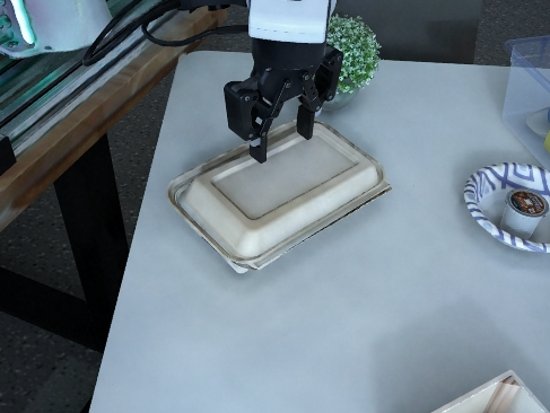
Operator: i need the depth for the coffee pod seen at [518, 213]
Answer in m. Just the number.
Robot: 0.702
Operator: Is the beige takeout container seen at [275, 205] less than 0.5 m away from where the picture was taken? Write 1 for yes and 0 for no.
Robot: 0
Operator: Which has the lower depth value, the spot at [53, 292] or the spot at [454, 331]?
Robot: spot at [454, 331]
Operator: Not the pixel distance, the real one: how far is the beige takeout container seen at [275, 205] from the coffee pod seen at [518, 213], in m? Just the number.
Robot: 0.279
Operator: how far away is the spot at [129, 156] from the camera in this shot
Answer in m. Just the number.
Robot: 1.941
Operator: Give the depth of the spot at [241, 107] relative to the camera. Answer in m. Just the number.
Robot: 0.594
